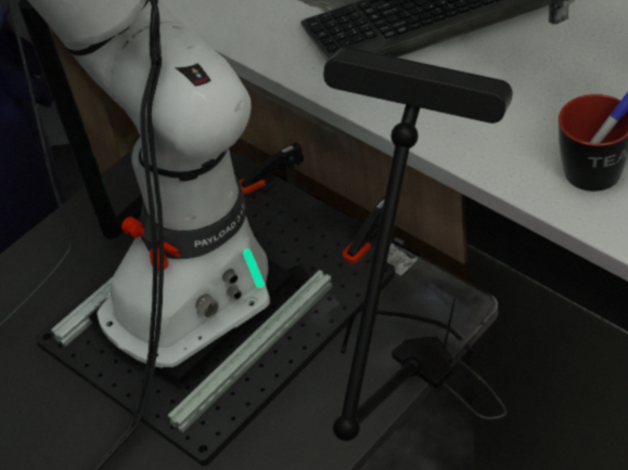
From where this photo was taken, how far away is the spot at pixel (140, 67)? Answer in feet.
4.0
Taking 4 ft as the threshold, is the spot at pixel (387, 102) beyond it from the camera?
Yes.
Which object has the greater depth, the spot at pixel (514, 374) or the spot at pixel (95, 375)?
spot at pixel (514, 374)
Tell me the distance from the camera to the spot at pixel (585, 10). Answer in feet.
5.4
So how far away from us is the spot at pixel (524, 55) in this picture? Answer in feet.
5.3
